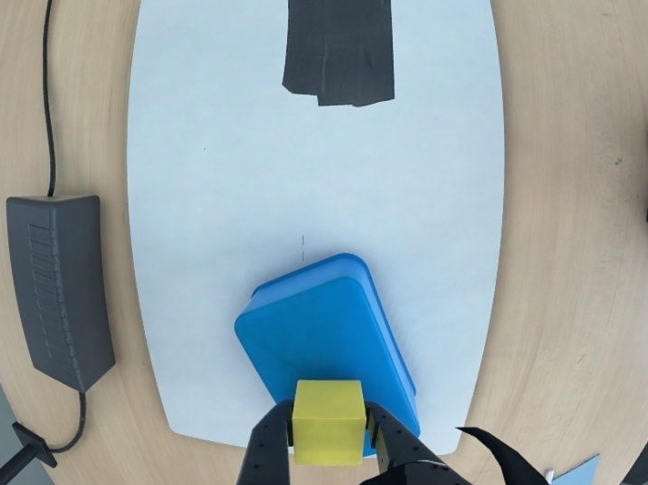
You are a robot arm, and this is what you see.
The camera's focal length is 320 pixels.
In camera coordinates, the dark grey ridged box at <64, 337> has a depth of 13.9 centimetres.
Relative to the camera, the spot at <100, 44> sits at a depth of 14.8 centimetres.
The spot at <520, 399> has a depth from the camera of 16.9 centimetres.
